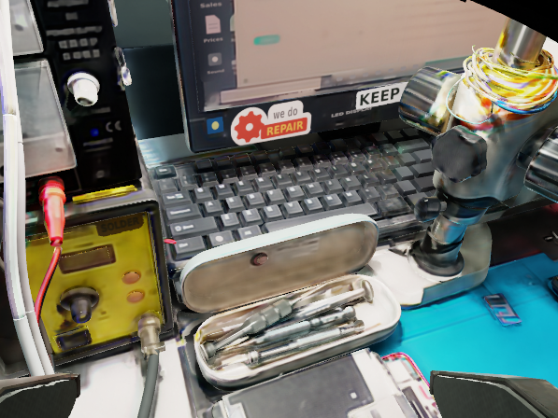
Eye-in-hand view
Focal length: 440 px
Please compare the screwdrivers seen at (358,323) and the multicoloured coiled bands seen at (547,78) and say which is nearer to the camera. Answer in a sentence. The nearer to the camera, of the screwdrivers seen at (358,323) and the multicoloured coiled bands seen at (547,78), is the multicoloured coiled bands.
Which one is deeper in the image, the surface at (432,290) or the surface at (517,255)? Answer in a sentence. Between the surface at (432,290) and the surface at (517,255), the one that lies farther from the camera is the surface at (517,255).
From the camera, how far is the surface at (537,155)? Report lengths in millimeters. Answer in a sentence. The surface at (537,155) lies at roughly 282mm from the camera.
